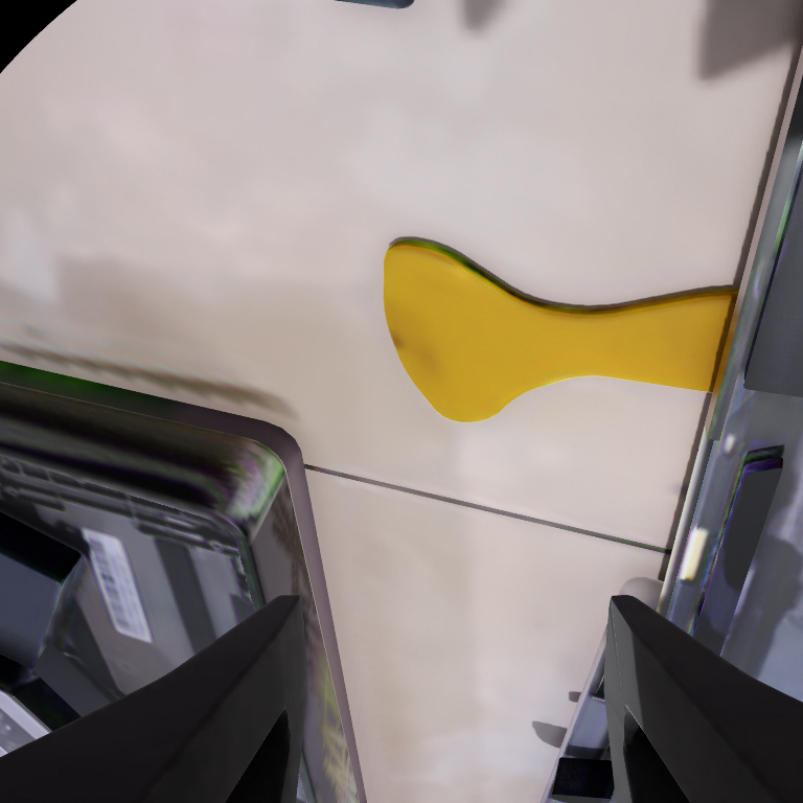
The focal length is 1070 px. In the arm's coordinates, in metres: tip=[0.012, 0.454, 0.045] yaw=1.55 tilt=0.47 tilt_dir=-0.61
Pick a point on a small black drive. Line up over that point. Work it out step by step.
Small black drive: at (6, 571)
Going straight down, the gripper lands at: (604, 173)
Gap right in the image ≈ -0.151 m
Gap up in the image ≈ -0.137 m
Image right, in the arm's axes = (cos(yaw), sin(yaw)) = (cos(1.55), sin(1.55)) = (0.021, 1.000)
Image up, in the arm's axes = (-sin(yaw), cos(yaw)) = (-1.000, 0.021)
Move = gap right × image right + gap up × image up = -0.151 × (0.021, 1.000) + (-0.137) × (-1.000, 0.021) = (0.134, -0.154) m
New position = tip + move = (0.012, 0.454) + (0.134, -0.154) = (0.146, 0.300) m
Length of the move = √(0.134² + (-0.154)²) = 0.204 m
Lined up already (within 0.02 m)? 0.204 ≥ 0.02, so no
